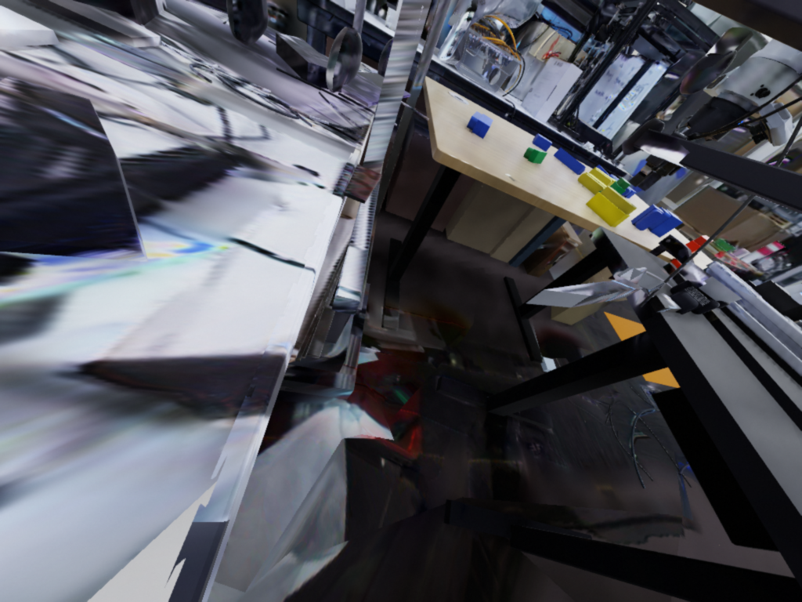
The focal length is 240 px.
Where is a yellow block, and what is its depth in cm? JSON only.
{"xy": [603, 204], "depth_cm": 63.5}
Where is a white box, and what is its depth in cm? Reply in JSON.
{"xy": [549, 81], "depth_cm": 111.4}
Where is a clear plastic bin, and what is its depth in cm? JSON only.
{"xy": [493, 65], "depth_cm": 105.0}
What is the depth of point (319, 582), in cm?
60.1
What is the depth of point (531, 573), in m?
0.777
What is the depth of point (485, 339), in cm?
132.3
